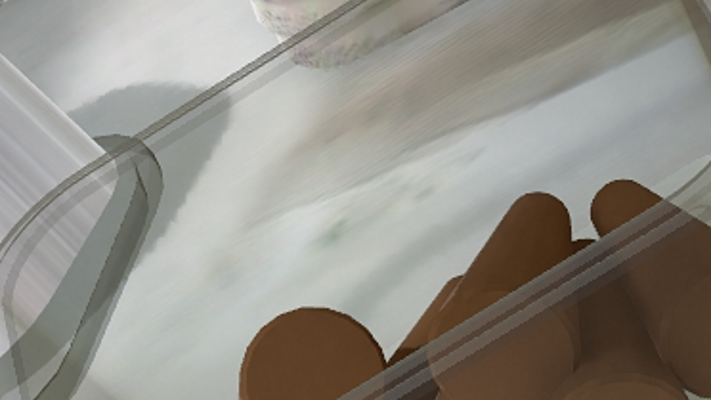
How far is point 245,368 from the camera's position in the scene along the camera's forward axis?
0.377 meters

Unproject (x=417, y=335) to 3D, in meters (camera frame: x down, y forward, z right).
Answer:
(0.016, 0.399, 0.007)

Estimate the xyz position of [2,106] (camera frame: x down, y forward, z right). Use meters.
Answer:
(-0.013, 0.458, -0.049)

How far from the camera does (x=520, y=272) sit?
1.222 ft

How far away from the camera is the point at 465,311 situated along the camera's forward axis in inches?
14.55

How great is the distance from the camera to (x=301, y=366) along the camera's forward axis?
37.8 centimetres

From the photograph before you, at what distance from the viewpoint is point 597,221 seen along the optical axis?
1.321ft

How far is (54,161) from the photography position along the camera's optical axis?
46.4 centimetres

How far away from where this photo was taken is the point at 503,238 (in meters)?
0.387

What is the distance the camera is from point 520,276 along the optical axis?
37.1 centimetres

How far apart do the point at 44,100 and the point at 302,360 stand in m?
0.102

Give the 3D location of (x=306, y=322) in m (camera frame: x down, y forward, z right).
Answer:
(0.014, 0.379, -0.006)

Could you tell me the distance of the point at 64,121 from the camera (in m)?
0.469
